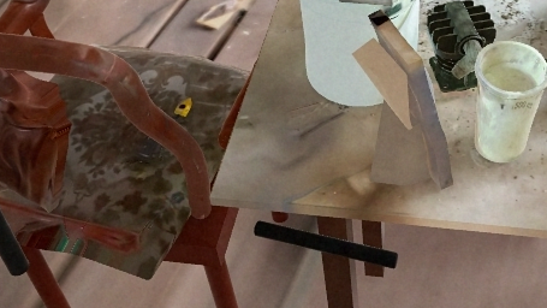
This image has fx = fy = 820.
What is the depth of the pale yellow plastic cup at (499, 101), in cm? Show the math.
Physical size ≈ 8.3 cm
Edges: (477, 101), (539, 101)
Size in pixels = 539 − 477 = 62 px
Distance = focal length × physical size / size in pixels = 820 × 8.3 / 62 = 109.8 cm
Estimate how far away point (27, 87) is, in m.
1.175
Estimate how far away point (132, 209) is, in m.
1.522
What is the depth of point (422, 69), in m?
0.980
